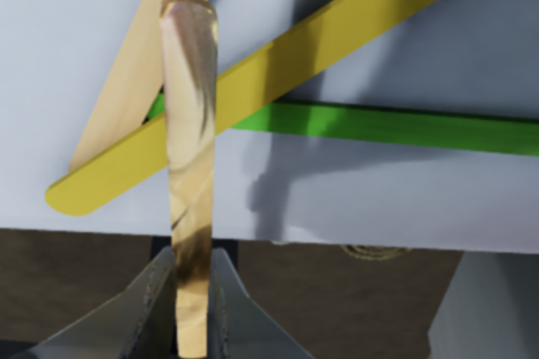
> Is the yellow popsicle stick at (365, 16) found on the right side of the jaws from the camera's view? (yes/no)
yes
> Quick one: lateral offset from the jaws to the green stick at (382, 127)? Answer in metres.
0.05 m right
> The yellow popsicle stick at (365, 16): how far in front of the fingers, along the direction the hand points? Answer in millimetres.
21 mm
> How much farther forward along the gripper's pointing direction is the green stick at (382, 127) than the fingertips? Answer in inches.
1 in
